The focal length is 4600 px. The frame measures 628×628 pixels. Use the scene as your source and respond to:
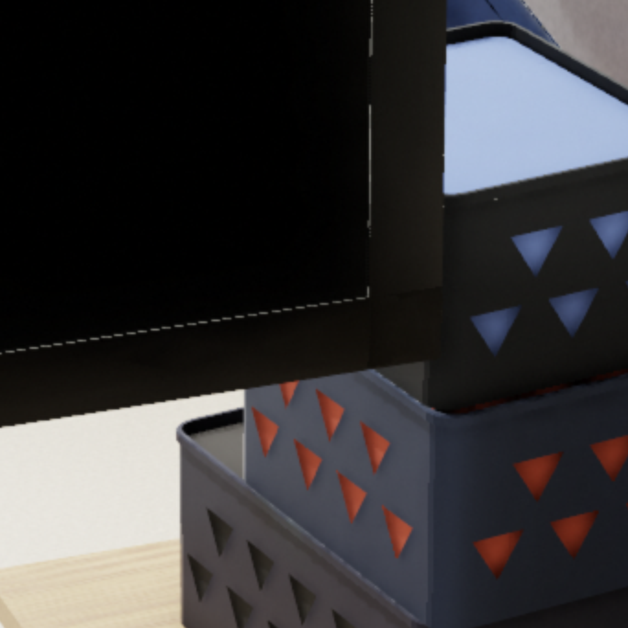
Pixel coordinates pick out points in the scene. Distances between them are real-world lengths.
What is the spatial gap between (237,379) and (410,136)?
0.15 m

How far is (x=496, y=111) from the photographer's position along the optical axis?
247.3 centimetres

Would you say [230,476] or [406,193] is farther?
[230,476]

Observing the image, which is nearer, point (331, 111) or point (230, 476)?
point (331, 111)

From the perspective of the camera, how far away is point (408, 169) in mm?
2293

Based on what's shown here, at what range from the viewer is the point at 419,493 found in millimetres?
2422

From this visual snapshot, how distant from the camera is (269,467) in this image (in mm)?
2572

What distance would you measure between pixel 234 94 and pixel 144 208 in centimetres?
7.1

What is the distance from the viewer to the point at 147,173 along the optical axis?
224.1cm

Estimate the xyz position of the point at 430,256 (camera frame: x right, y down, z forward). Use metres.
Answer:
(0.059, -0.029, 2.317)

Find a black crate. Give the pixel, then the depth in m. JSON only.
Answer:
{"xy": [537, 357], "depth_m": 2.408}

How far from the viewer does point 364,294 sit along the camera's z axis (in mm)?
2312

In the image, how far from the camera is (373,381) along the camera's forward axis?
2.44 metres

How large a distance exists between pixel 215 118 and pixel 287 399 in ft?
1.09

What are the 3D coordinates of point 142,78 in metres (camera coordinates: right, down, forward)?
(-0.083, -0.114, 2.220)

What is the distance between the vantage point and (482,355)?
7.838 feet

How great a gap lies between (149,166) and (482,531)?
31.1cm
